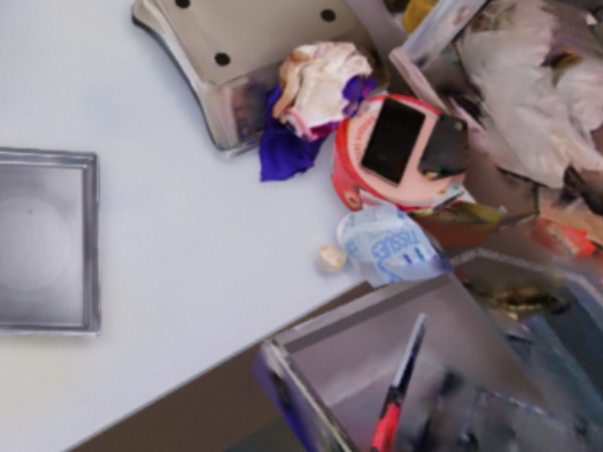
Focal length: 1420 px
From where this photo was taken, how far away is the beige scale located at (218, 20)?
2.54 m
If I'm looking through this camera, how far away is the white bags located at (539, 110)?
2.62 m
how far apart the white bags located at (539, 110) and the purple cloth located at (289, 147)
0.47 m
